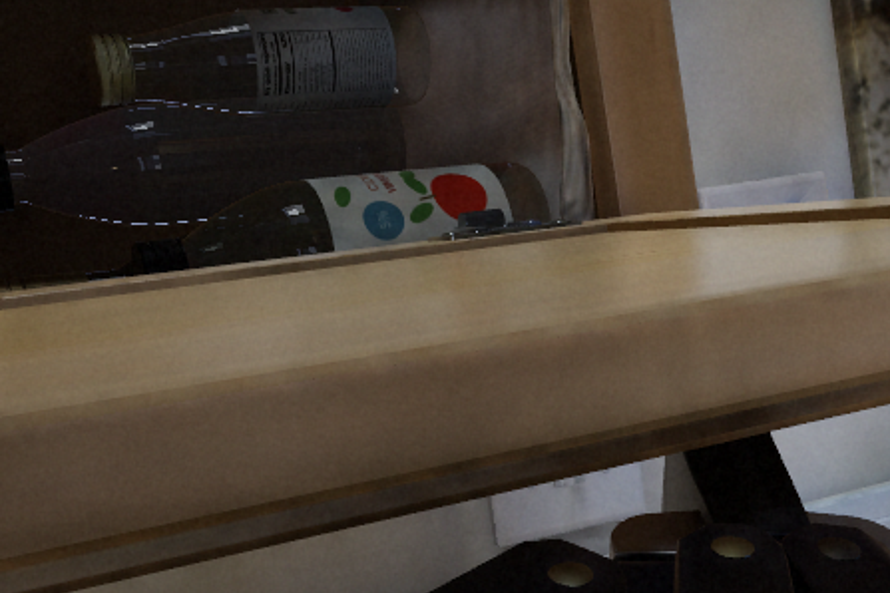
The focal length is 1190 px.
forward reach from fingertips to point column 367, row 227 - 358 millimeters
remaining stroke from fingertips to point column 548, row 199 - 403 millimeters
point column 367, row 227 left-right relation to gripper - Left
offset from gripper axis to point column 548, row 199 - Left 9 millimeters, down 52 millimeters
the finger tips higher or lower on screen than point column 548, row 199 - Lower
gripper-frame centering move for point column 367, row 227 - Left 90 millimeters, down 54 millimeters
